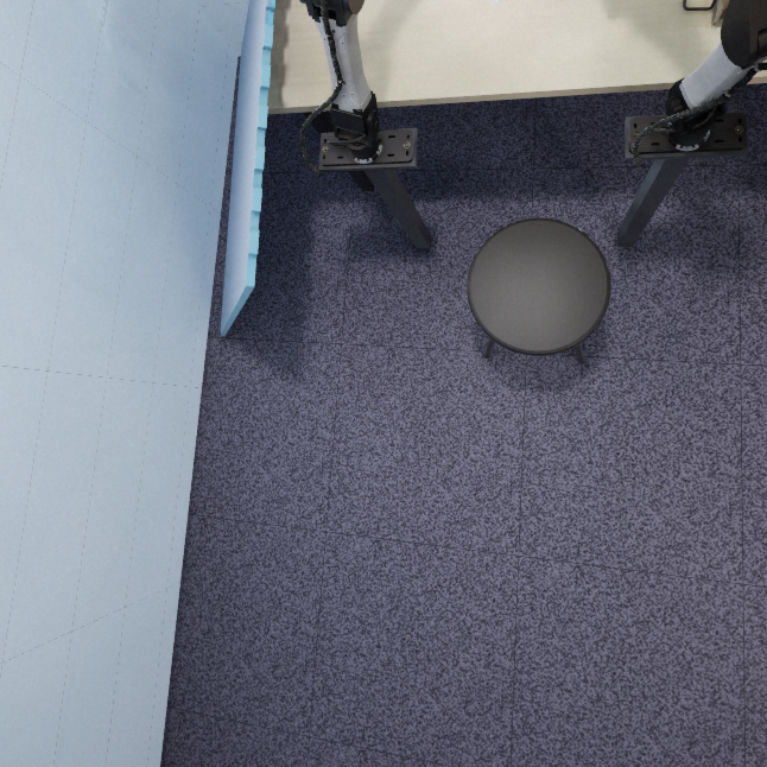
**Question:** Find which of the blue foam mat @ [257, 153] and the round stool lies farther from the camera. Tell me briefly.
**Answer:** The round stool, by depth.

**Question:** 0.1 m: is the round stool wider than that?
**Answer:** yes

